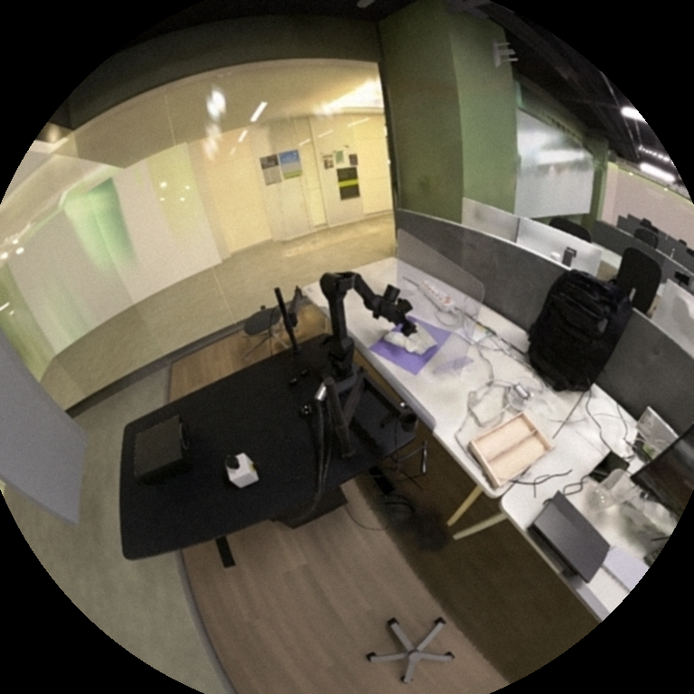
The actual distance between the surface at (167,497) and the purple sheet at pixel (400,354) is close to 1.102 m.
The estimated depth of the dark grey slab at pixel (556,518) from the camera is 0.438 m.
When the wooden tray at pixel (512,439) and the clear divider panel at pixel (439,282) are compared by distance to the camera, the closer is the wooden tray.
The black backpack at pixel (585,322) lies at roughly 0.636 m from the camera.
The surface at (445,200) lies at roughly 2.078 m from the camera.
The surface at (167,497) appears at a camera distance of 0.658 m.
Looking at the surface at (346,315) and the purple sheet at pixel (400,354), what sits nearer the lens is the purple sheet at pixel (400,354).
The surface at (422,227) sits 1.481 m from the camera.
